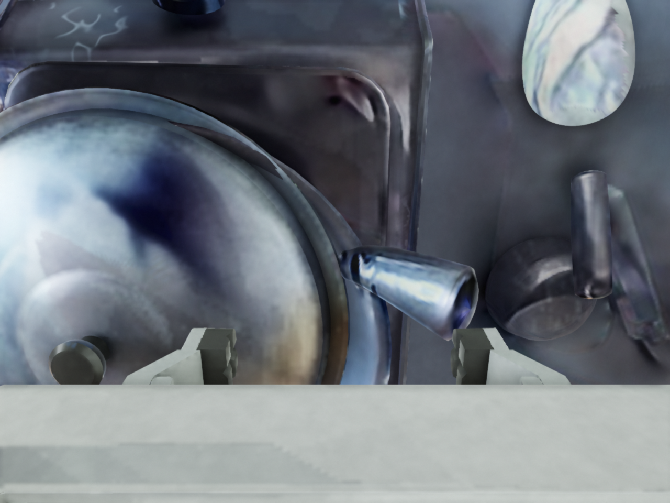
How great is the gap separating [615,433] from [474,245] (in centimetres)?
40.6

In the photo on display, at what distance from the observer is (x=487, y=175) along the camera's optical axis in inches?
19.36

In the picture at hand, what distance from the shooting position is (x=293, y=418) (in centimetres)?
12.4

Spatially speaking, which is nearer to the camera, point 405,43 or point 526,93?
point 405,43

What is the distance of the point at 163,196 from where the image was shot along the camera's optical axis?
0.27 metres

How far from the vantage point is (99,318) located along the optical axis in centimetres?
27.6

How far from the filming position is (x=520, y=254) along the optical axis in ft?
1.66

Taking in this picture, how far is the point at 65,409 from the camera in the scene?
12.7 cm

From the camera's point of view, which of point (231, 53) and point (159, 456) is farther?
point (231, 53)

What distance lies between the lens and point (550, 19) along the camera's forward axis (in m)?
0.42

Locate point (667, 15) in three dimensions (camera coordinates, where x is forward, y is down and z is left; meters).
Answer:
(0.439, -0.195, -0.275)

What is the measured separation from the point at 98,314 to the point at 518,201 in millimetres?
381

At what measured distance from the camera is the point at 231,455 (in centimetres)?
11.4

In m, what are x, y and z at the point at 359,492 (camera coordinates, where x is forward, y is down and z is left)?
(0.104, 0.048, -0.005)

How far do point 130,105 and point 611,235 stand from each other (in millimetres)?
445

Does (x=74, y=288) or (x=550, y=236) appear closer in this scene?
(x=74, y=288)

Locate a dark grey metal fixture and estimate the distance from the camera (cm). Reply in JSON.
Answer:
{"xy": [558, 278], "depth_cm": 48.1}

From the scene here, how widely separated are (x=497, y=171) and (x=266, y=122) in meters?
0.23
